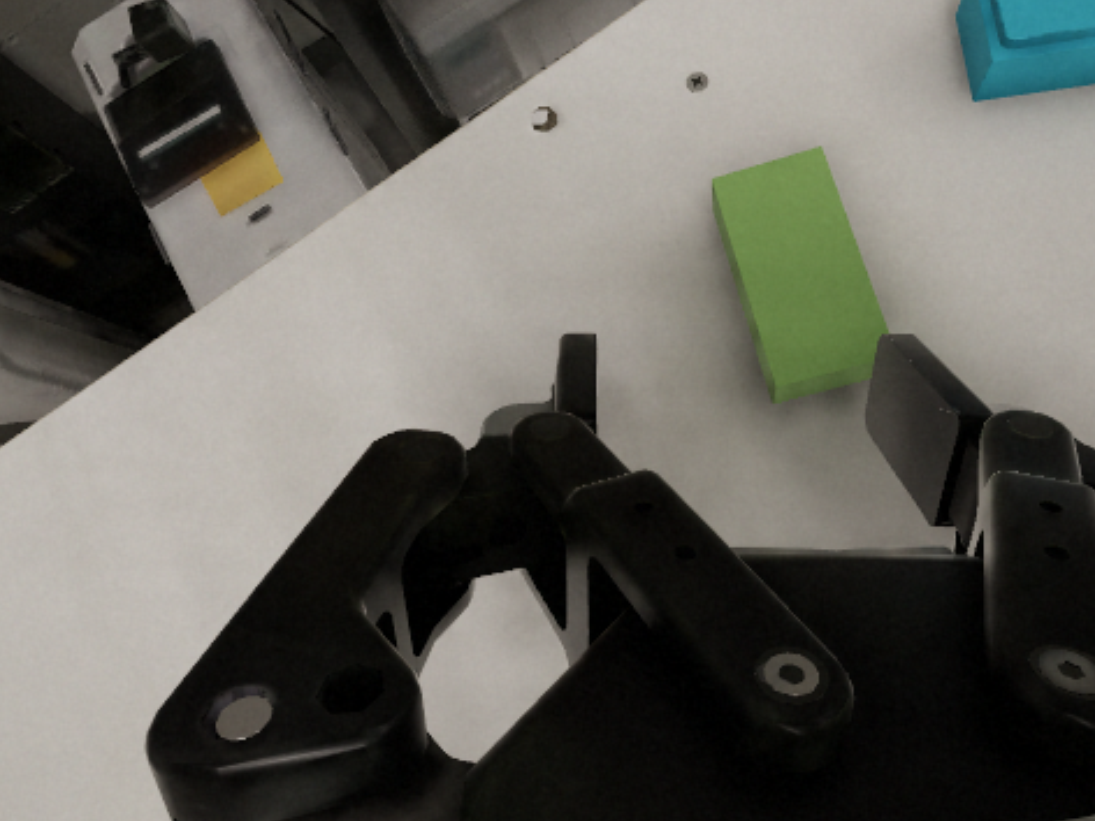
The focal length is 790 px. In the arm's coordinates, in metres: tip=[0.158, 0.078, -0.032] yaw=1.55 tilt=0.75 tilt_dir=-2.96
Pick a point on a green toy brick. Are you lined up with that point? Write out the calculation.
Green toy brick: at (799, 335)
Spot straight below the gripper: (729, 431)
Offset right in the picture: about 0.019 m
Offset up in the picture: about 0.020 m
Picture right, in the arm's axes = (cos(yaw), sin(yaw)) = (cos(1.55), sin(1.55)) = (0.021, 1.000)
Picture up, in the arm's axes = (-sin(yaw), cos(yaw)) = (-1.000, 0.021)
Move = offset right * picture right + offset up * picture up = 0.019 * (0.021, 1.000) + 0.020 * (-1.000, 0.021) = (-0.020, 0.019) m
Goal = tip + move = (0.158, 0.078) + (-0.020, 0.019) = (0.138, 0.097) m
Distance to move = sqrt((-0.020)^2 + 0.019^2) = 0.028 m
Lined up (within 0.02 m)? 0.028 >= 0.02, so no
